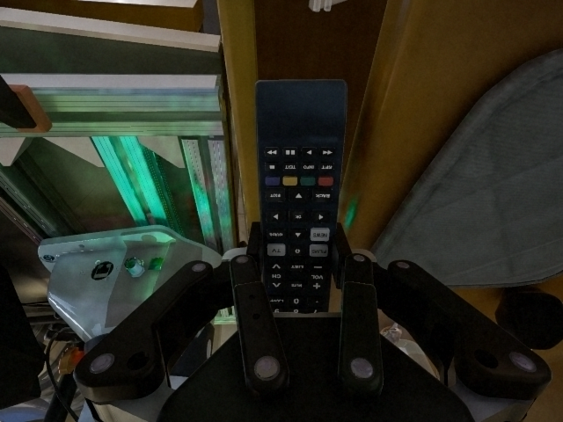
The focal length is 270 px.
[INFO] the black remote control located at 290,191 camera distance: 5.5 in.
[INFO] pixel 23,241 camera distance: 15.1 in.
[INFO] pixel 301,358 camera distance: 3.3 in.
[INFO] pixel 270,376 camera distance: 2.8 in.
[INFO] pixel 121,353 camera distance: 3.2 in.
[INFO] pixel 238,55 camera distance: 6.1 in.
